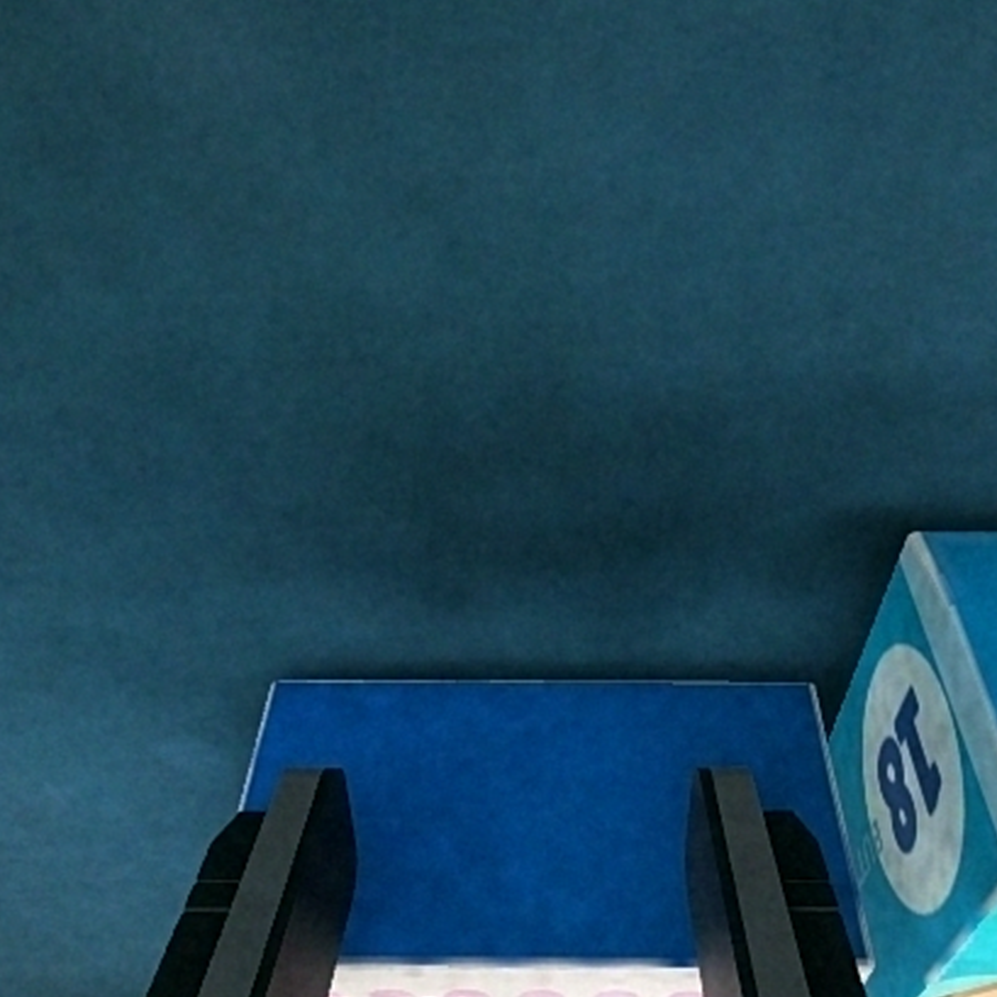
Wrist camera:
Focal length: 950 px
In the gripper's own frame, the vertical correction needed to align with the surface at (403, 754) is 1.3cm down.
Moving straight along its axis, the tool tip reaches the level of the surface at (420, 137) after 2.1cm.
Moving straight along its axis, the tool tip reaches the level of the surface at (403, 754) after 3.0cm.
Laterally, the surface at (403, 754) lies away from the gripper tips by 2.0cm left.
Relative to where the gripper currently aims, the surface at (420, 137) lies 0.9cm left and 8.1cm up.
